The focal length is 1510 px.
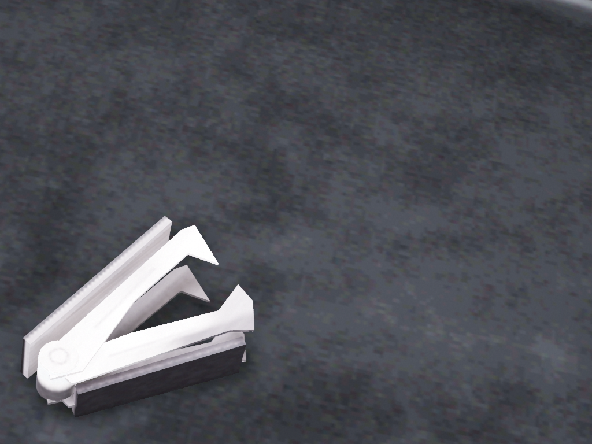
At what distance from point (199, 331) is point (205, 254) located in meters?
0.02

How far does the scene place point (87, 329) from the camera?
0.37 meters

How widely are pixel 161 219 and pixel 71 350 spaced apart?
0.151ft

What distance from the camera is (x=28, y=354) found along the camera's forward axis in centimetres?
37.4

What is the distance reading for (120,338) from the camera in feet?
1.23

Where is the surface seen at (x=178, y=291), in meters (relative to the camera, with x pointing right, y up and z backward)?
(-0.031, -0.018, -0.402)

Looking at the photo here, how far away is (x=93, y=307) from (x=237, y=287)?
0.04 m

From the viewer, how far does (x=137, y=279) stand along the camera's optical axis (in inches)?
15.10

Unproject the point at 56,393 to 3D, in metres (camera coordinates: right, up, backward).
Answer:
(-0.059, -0.042, -0.372)

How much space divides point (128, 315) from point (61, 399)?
0.03 metres

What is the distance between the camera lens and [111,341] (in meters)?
0.37

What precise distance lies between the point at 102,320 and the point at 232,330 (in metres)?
0.03

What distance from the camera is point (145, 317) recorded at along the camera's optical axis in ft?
1.29

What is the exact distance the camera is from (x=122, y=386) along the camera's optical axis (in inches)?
14.74

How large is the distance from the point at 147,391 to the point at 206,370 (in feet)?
0.05

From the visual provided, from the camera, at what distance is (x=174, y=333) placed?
1.239 ft

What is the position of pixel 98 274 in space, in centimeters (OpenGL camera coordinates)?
(-5.0, -1.3, -38.4)

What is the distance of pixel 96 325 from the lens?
1.229ft
